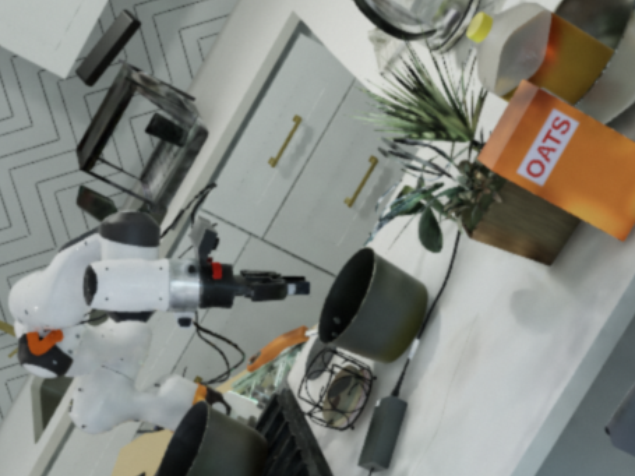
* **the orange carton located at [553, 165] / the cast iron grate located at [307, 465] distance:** 83 cm.
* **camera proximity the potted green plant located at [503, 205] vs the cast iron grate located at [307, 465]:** The potted green plant.
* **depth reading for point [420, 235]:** 241 cm.
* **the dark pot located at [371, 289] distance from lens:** 263 cm.
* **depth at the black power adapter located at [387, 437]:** 255 cm.
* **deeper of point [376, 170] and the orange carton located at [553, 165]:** Point [376, 170].
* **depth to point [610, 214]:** 219 cm.
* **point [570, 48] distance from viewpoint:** 230 cm.
